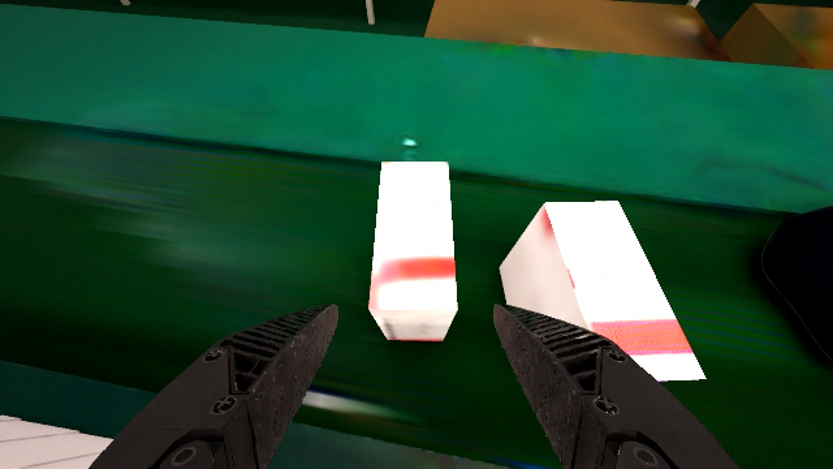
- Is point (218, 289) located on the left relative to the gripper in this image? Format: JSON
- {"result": true}
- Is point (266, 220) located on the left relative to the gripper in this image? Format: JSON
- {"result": true}
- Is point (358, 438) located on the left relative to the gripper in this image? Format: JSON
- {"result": true}
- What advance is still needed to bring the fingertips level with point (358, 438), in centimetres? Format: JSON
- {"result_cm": 6.5}
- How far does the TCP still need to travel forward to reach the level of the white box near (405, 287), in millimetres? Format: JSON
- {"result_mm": 41}
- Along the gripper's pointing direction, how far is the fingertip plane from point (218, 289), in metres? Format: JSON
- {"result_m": 0.169}
